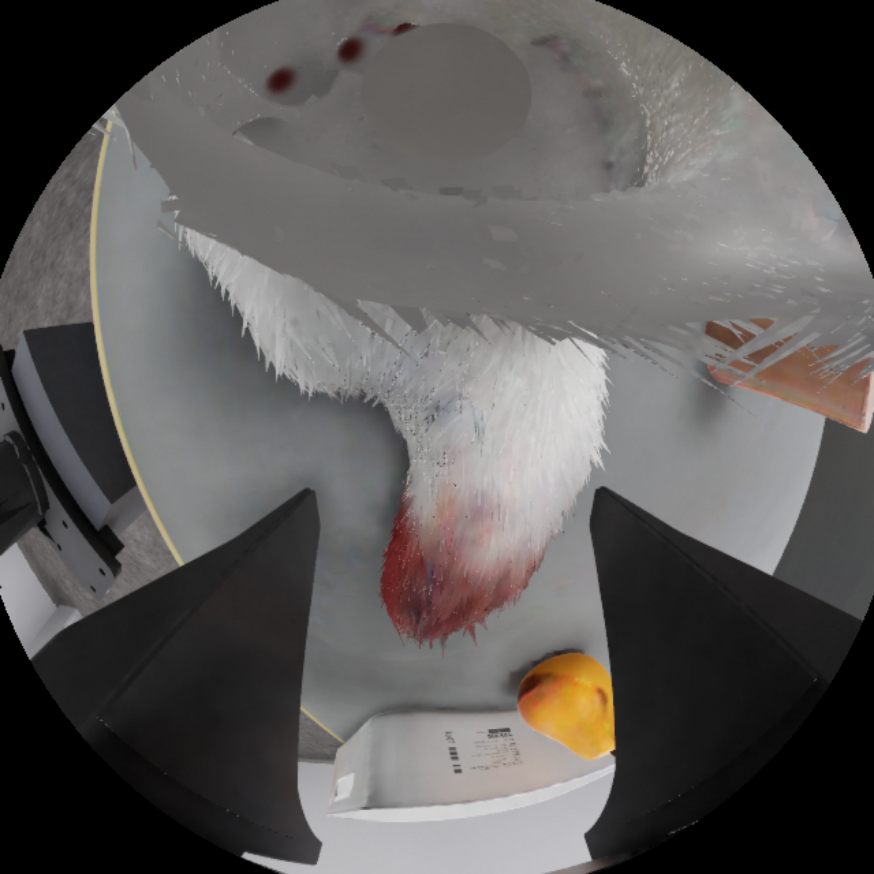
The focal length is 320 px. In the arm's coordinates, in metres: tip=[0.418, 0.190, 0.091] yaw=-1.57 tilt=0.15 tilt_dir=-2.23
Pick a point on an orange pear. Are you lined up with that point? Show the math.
Orange pear: at (559, 703)
Spot straight below the gripper: (438, 455)
Offset right in the image ≈ 0.071 m
Offset up in the image ≈ -0.162 m
Image right, in the arm's axes = (cos(yaw), sin(yaw)) = (cos(-1.57), sin(-1.57)) = (0.001, -1.000)
Image up, in the arm's axes = (-sin(yaw), cos(yaw)) = (1.000, 0.001)
Move = offset right × image right + offset up × image up = 0.071 × (0.001, -1.000) + (-0.162) × (1.000, 0.001) = (-0.162, -0.071) m
New position = tip + move = (0.418, 0.190) + (-0.162, -0.071) = (0.256, 0.119) m
Length of the move = √((-0.162)² + (-0.071)²) = 0.177 m
Lined up (within 0.02 m)? 0.177 ≥ 0.02, so no
